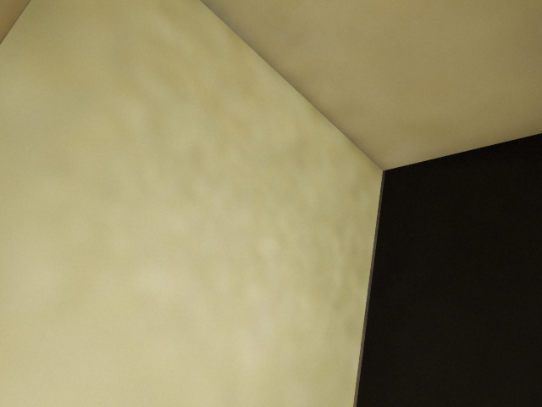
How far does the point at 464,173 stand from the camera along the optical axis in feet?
8.812

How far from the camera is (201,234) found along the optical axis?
1902mm

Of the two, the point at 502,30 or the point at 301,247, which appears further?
the point at 301,247

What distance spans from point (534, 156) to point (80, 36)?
251.6 centimetres

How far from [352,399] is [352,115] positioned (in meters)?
1.819

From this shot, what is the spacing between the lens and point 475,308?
2.256 meters

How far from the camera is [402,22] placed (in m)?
1.981

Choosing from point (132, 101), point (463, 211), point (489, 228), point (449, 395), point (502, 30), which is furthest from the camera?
point (463, 211)

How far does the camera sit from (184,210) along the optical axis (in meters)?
1.856

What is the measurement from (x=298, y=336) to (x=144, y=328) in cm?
94.4

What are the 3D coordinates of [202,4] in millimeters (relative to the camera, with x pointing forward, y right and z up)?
(2136, -365, 1063)

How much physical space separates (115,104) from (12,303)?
0.868m

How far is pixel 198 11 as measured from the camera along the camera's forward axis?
2.107 meters

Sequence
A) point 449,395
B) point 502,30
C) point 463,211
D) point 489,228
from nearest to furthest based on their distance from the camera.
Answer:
point 502,30
point 449,395
point 489,228
point 463,211

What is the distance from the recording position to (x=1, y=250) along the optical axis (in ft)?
4.368

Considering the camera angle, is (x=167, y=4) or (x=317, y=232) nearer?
(x=167, y=4)

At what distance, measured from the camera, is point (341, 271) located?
8.609 feet

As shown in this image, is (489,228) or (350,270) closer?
(489,228)

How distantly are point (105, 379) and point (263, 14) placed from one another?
73.58 inches

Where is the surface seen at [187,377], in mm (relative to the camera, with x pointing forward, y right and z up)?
(1738, -364, -759)

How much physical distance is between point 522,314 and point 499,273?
247 mm

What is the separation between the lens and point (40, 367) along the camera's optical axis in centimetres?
135.8

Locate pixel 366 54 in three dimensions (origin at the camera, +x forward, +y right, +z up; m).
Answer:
(2.207, 0.524, 0.817)
